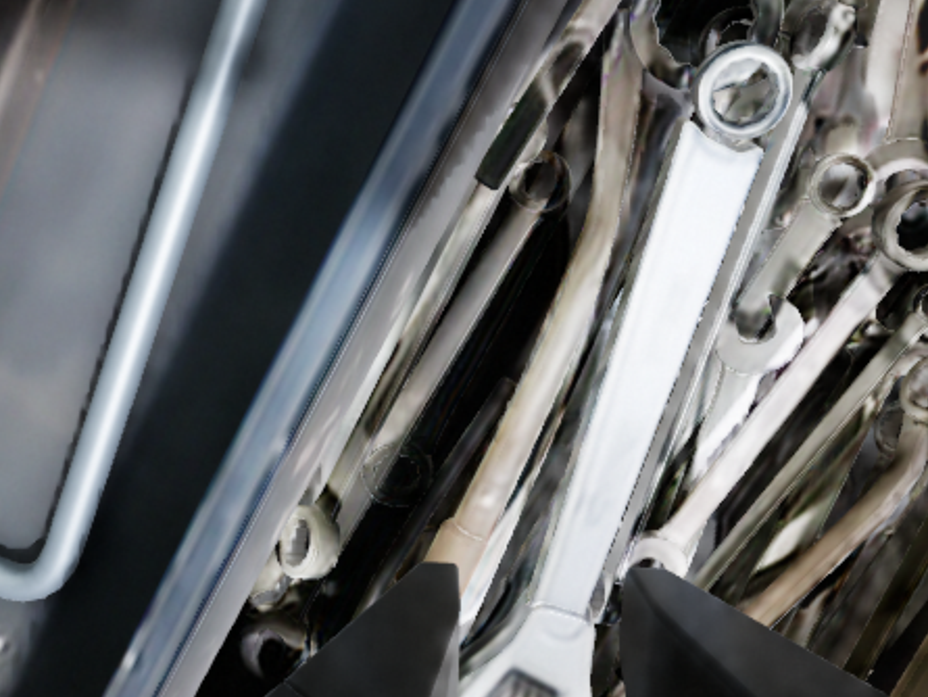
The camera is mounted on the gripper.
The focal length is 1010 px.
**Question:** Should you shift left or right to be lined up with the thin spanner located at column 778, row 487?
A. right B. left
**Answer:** A. right

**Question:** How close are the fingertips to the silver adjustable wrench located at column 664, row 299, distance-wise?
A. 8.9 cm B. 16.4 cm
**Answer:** B. 16.4 cm

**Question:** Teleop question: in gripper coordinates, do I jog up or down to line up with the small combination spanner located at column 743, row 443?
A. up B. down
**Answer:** B. down

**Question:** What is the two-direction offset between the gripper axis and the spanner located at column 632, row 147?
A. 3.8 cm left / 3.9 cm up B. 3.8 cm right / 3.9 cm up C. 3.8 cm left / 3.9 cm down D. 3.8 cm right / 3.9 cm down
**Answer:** B. 3.8 cm right / 3.9 cm up

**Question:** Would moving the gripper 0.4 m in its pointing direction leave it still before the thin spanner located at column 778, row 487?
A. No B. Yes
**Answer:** A. No

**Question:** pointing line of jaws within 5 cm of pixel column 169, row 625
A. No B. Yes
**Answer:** A. No

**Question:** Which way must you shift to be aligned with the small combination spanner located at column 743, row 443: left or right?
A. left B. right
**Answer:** B. right

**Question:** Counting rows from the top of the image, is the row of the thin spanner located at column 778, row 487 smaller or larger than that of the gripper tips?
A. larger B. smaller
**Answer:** B. smaller

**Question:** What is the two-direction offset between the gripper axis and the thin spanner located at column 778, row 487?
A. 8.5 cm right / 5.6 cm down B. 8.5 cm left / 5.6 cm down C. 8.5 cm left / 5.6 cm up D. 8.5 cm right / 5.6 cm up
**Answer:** A. 8.5 cm right / 5.6 cm down

